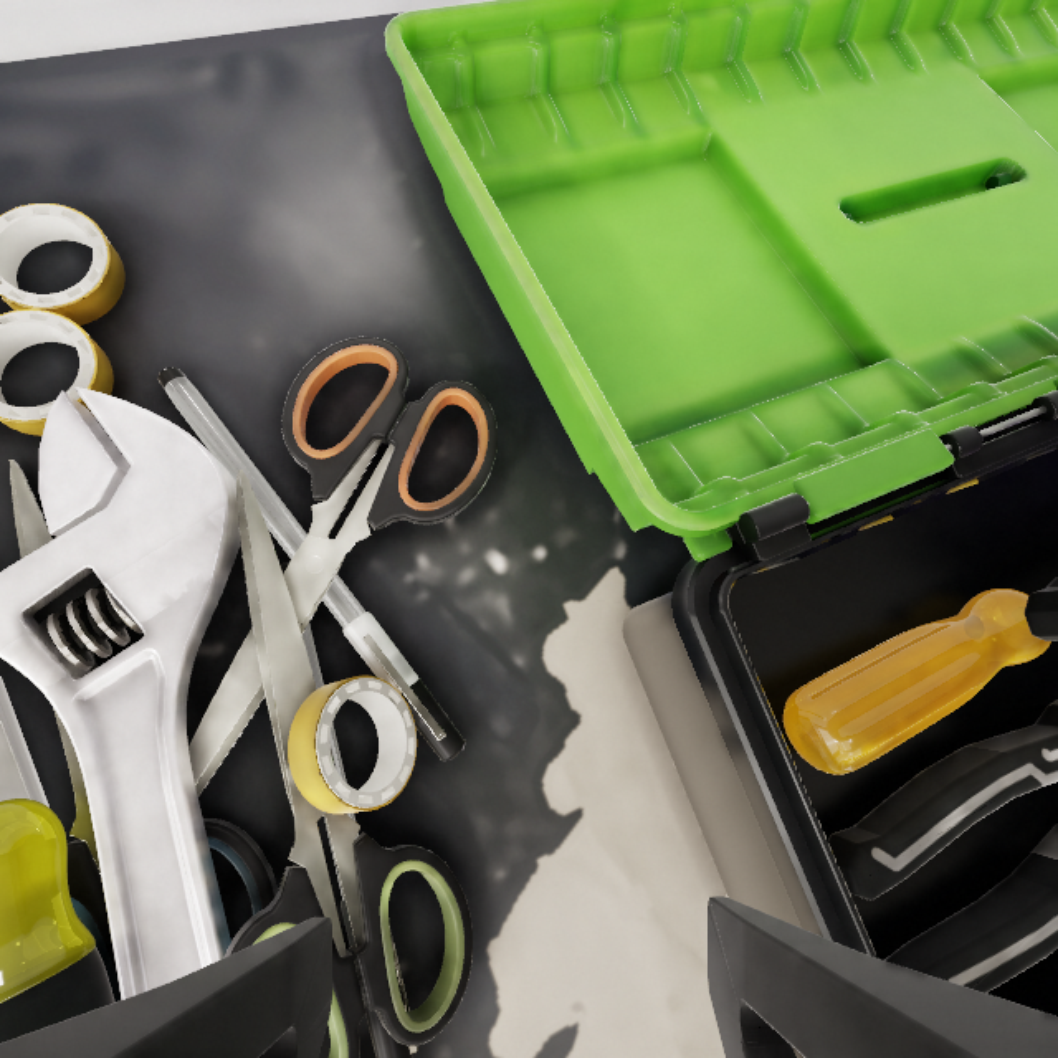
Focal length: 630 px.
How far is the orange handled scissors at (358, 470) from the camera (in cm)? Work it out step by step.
Physical span: about 5.3 cm
Edges: (292, 384), (397, 520)
Apparent span = sqrt((397 - 292)^2 + (520 - 384)^2) = 172 px
Depth = focal length * physical span / apparent span = 630 * 5.3 / 172 = 19.4 cm
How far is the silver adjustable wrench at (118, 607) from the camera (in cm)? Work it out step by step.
Physical span: about 13.8 cm
Edges: (111, 940), (123, 400)
Apparent span = sqrt((123 - 111)^2 + (940 - 400)^2) = 540 px
Depth = focal length * physical span / apparent span = 630 * 13.8 / 540 = 16.1 cm
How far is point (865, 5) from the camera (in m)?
0.27
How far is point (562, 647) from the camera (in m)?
0.21
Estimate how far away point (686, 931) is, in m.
0.20
